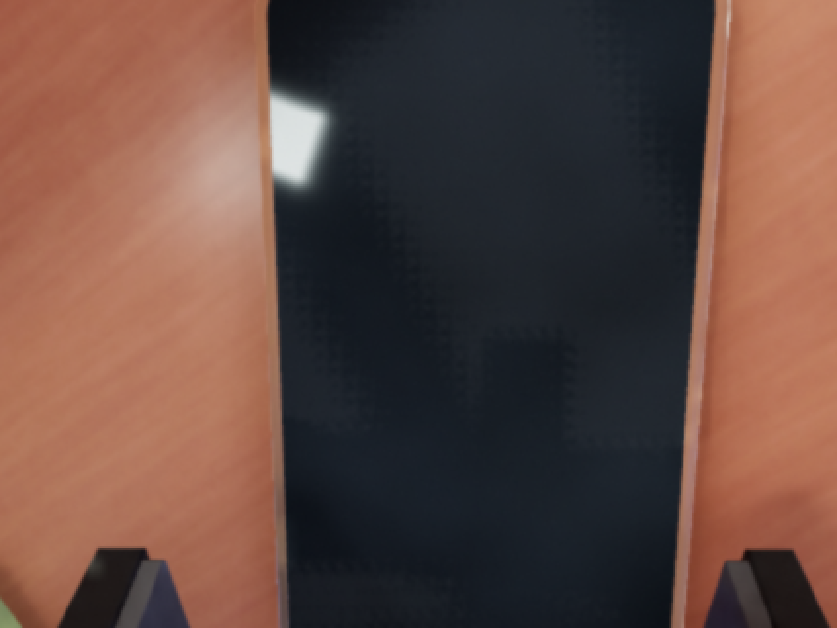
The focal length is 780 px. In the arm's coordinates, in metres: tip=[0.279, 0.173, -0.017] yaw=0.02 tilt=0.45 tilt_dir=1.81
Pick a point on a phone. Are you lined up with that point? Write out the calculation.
Phone: at (431, 601)
Spot straight below the gripper: (462, 544)
Error right in the image ≈ -0.006 m
Error up in the image ≈ -0.012 m
Image right, in the arm's axes = (cos(yaw), sin(yaw)) = (cos(0.02), sin(0.02)) = (1.000, 0.020)
Image up, in the arm's axes = (-sin(yaw), cos(yaw)) = (-0.020, 1.000)
Move = error right × image right + error up × image up = -0.006 × (1.000, 0.020) + (-0.012) × (-0.020, 1.000) = (-0.006, -0.012) m
New position = tip + move = (0.279, 0.173) + (-0.006, -0.012) = (0.273, 0.161) m
Length of the move = √((-0.006)² + (-0.012)²) = 0.013 m
Lined up (within 0.02 m)? 0.013 < 0.02, so yes
